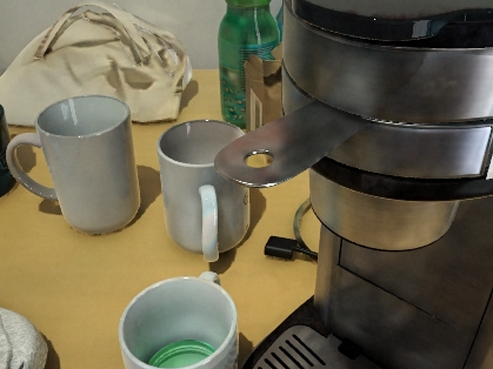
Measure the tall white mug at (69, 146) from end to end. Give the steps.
Actual span ≈ 13.7 cm
Edges: (64, 98), (79, 231)
Span in the image = √((79 − 64)² + (231 − 98)²) = 134 px
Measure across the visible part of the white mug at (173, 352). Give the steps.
Actual span ≈ 7.7 cm
Edges: (121, 352), (238, 352)
Span in the image = 238 − 121 = 117 px
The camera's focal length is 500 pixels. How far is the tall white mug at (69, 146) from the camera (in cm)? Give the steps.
Depth = focal length × actual span / span in the image = 500 × 13.7 / 134 = 51.1 cm
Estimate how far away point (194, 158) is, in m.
0.531
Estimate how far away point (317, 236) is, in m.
0.528
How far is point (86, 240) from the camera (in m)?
0.522
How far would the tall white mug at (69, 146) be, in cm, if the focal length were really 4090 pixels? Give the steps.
Depth = focal length × actual span / span in the image = 4090 × 13.7 / 134 = 418.2 cm
